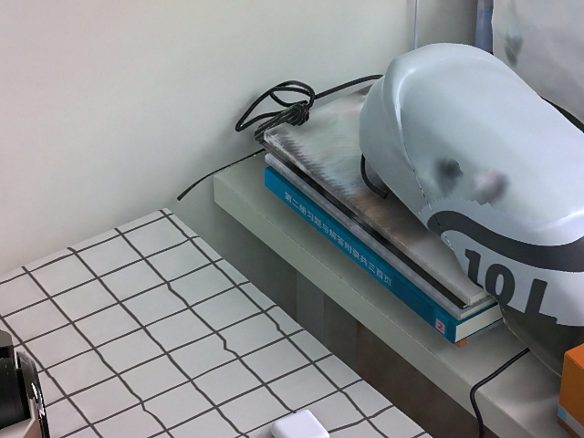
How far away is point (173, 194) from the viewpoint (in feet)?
6.11

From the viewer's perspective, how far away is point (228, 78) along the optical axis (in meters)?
1.83

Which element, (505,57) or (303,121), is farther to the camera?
(505,57)

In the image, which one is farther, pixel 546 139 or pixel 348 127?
pixel 348 127

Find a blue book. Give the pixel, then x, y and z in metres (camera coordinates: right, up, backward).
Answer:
(412,292), at (0.101, -0.061, -1.661)

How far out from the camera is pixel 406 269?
1.67m

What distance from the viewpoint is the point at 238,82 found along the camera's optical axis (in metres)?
1.84

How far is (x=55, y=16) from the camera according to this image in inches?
65.23

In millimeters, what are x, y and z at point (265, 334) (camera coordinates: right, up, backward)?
(-23, -98, -1697)

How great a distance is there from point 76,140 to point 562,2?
46.4 centimetres

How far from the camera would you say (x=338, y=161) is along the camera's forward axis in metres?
1.77

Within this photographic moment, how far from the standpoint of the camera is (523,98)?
1.69 m

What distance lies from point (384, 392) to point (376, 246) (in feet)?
1.91

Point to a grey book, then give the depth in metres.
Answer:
(391,246), 1.690 metres

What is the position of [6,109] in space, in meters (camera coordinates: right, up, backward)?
(-0.239, 0.092, -1.673)

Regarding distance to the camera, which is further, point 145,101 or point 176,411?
point 145,101

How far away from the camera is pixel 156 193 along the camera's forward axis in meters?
1.85

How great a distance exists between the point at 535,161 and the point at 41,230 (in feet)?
1.48

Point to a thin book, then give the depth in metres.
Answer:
(338, 217), 1.731 metres

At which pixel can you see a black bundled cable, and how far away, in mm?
[301,110], 1790 mm

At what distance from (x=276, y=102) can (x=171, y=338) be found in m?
0.30
